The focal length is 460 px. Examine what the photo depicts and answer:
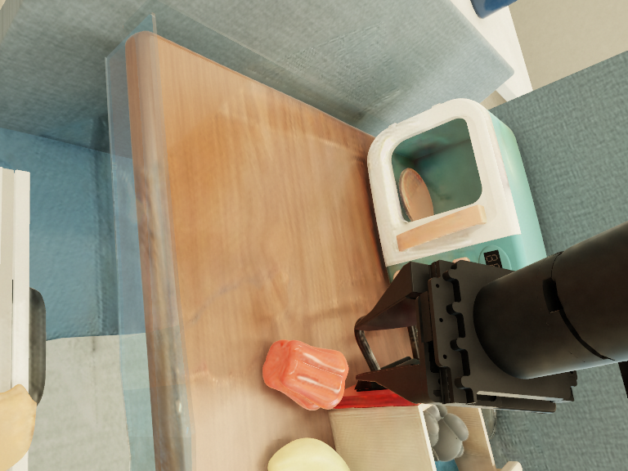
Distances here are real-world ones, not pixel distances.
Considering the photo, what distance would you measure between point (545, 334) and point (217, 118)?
28.7 cm

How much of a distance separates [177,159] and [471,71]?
48.2 cm

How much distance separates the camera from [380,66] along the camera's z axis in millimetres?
546

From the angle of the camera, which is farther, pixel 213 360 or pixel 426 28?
pixel 426 28

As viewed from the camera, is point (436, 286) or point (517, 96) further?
point (517, 96)

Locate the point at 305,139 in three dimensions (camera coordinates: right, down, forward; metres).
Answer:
(-0.009, -0.099, 0.469)

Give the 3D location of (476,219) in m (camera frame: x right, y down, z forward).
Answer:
(0.158, -0.016, 0.444)

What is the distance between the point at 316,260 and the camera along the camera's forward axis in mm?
430

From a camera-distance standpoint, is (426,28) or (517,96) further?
(517,96)

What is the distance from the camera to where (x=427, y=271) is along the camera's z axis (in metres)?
0.286

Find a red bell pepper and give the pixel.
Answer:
(292,362)

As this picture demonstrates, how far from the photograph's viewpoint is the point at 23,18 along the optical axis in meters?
0.337

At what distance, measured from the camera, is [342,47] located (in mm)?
489

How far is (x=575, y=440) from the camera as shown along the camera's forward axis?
1.603ft

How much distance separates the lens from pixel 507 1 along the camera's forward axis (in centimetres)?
102.3

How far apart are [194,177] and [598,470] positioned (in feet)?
1.637

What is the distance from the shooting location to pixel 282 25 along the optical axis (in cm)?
43.1

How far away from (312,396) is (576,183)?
1.263 ft
